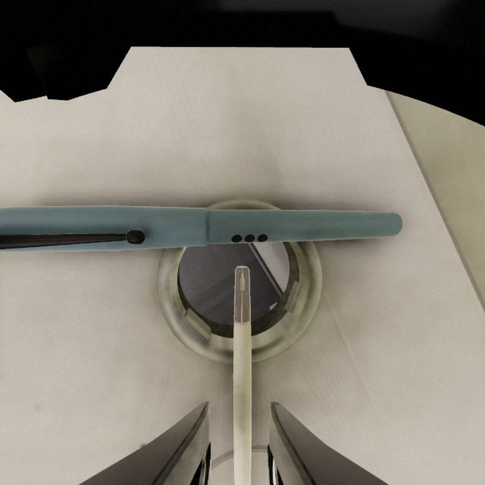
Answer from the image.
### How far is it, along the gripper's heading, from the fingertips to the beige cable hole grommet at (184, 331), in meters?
0.007 m or so.

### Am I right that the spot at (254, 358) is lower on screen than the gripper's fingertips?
No.

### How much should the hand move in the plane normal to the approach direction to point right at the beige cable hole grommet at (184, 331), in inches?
Aligning the claw with the beige cable hole grommet at (184, 331) in the tool frame takes 0.9 in to the left and 1.2 in up.

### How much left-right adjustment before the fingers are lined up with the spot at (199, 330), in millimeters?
Should be 16 mm to the left.

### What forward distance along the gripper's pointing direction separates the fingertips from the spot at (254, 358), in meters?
0.013 m forward.

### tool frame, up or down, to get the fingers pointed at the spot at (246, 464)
For pointing at the spot at (246, 464), the required vertical shift in gripper coordinates is down.

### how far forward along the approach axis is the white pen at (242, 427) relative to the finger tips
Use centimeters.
Approximately 0.7 cm.

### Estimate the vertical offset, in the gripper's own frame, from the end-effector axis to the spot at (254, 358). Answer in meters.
For the arm to point straight at the spot at (254, 358), its up/down shift in the gripper's own frame is 0.016 m up.

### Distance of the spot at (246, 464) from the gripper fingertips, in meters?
roughly 0.026 m

